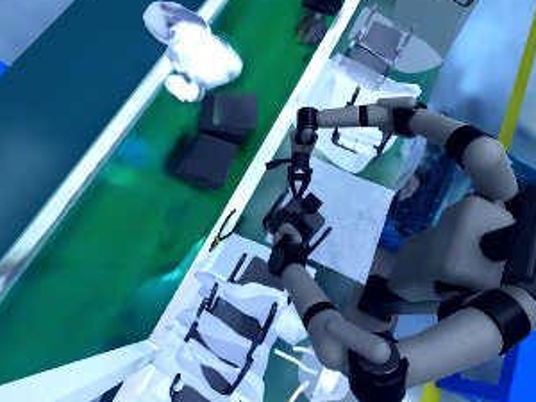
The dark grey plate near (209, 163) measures 0.4 ft across.
